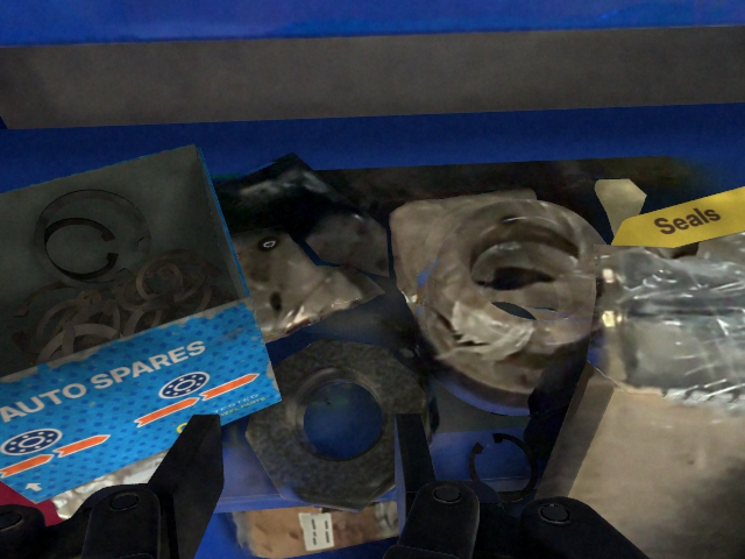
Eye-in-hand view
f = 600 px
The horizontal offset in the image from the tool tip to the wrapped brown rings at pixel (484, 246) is 0.099 metres right.
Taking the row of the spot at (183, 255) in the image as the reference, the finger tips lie below it.
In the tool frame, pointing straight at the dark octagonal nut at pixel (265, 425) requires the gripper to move down.
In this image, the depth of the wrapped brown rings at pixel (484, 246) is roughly 0.422 metres.
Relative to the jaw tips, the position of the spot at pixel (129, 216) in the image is higher.
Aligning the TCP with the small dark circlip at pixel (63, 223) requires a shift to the left.
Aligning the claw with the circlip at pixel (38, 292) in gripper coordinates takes 0.195 metres left and 0.014 metres down.
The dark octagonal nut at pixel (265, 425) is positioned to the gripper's left.
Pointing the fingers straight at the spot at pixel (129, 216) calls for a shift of 0.136 metres left and 0.035 metres up.
